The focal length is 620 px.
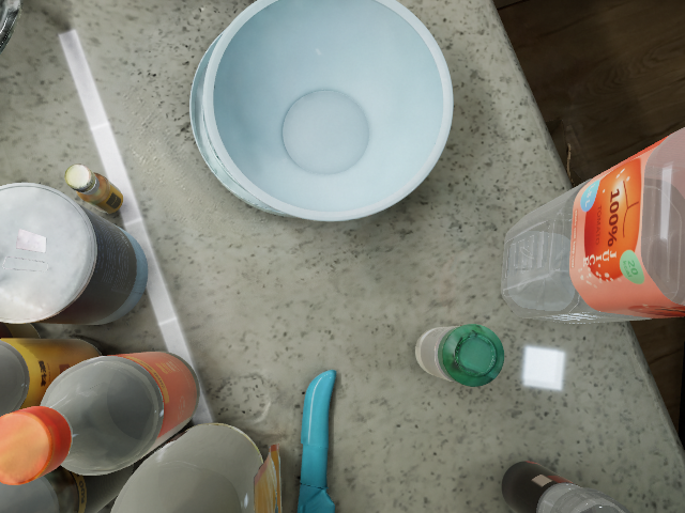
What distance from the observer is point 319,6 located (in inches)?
19.18

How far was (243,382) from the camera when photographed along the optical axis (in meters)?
0.508

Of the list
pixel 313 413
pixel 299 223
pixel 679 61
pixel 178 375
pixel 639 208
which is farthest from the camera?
pixel 679 61

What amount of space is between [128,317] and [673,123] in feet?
4.602

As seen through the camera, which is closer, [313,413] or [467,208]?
[313,413]

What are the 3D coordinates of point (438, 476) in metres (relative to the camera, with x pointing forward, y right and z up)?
(0.507, 0.078, -0.179)

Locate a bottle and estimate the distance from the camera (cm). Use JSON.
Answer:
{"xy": [104, 432], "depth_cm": 31.6}

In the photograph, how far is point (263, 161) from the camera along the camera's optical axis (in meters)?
0.508

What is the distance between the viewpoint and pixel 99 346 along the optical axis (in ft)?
1.655

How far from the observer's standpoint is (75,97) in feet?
1.739

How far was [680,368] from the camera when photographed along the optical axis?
1392 mm

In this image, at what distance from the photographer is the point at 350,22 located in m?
0.500

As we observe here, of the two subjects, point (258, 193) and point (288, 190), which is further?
point (288, 190)

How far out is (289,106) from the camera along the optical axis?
0.532 m

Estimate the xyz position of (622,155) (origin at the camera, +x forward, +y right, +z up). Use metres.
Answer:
(1.449, 0.653, 0.236)

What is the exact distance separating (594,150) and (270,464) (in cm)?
127.3

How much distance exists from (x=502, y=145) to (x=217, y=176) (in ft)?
0.814

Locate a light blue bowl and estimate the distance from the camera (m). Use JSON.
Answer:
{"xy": [353, 124], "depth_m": 0.533}

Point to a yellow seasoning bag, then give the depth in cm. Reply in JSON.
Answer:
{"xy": [271, 497], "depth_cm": 38.8}

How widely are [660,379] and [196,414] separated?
48.02 inches
